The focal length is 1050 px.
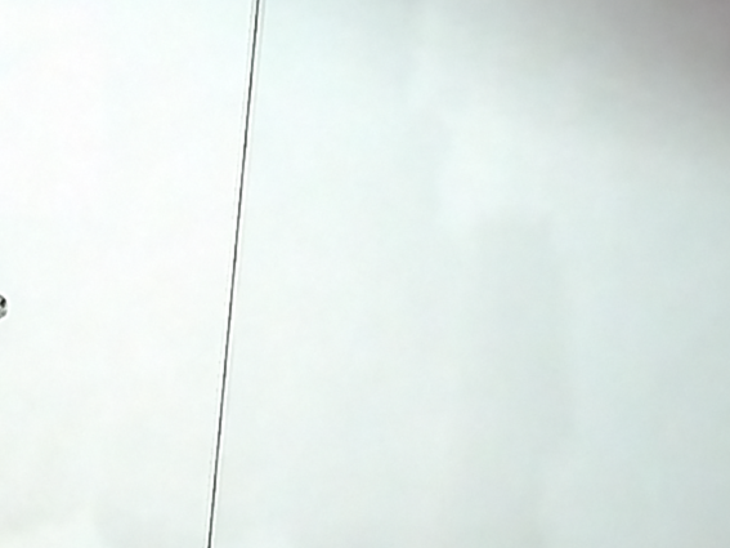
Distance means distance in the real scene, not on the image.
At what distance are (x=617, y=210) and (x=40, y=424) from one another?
0.21 m

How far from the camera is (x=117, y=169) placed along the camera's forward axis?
23.5 centimetres

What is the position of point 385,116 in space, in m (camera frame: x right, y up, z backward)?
(0.005, 0.042, -0.289)

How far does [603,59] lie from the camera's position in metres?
0.35

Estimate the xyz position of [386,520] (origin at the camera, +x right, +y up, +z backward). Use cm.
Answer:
(0.6, -6.9, -29.8)

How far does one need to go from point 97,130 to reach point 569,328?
0.18 metres

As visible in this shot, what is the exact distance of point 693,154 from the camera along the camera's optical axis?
386mm

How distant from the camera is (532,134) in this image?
329mm

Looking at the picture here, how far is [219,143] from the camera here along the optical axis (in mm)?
253

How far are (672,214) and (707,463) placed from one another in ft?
0.31

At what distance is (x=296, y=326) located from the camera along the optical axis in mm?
273

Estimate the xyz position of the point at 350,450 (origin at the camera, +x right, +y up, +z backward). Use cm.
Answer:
(-0.4, -4.8, -28.8)

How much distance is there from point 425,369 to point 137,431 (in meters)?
0.10

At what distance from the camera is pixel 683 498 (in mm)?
396

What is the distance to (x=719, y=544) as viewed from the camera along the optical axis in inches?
16.27

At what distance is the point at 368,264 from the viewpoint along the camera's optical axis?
288 mm
